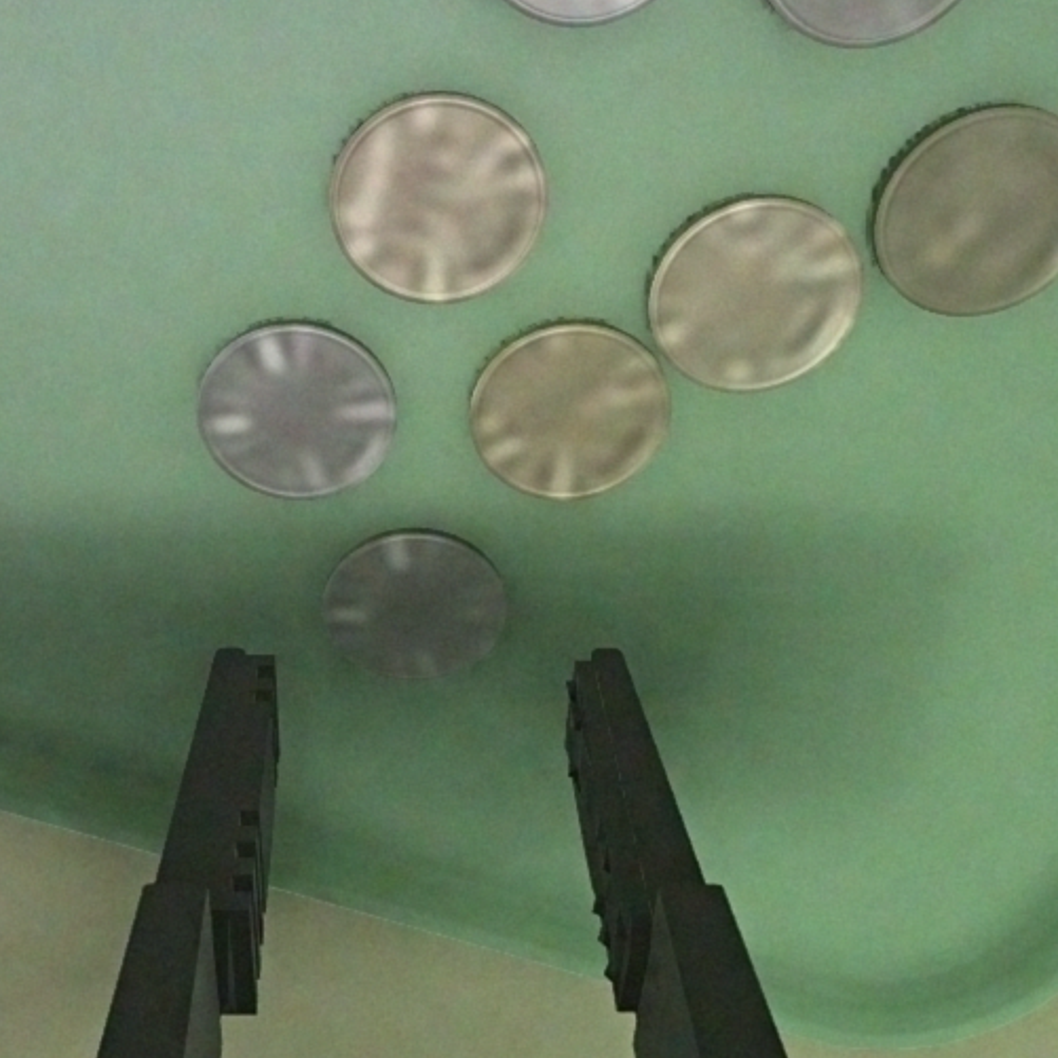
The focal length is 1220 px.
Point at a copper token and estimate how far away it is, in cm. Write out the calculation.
Position in the image: (419, 205)
Edges: (329, 197), (548, 197)
Size in pixels = 548 - 329 = 219 px
Real size ≈ 2.4 cm
Distance from the camera = focal length × real size / size in pixels = 1220 × 2.4 / 219 = 13.4 cm
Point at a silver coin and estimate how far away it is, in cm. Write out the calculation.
Position in the image: (385, 590)
Edges: (323, 605), (506, 605)
Size in pixels = 506 - 323 = 183 px
Real size ≈ 2.4 cm
Distance from the camera = focal length × real size / size in pixels = 1220 × 2.4 / 183 = 16.0 cm
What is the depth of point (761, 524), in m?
0.15
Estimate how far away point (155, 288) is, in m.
0.14
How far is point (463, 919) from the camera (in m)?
0.18
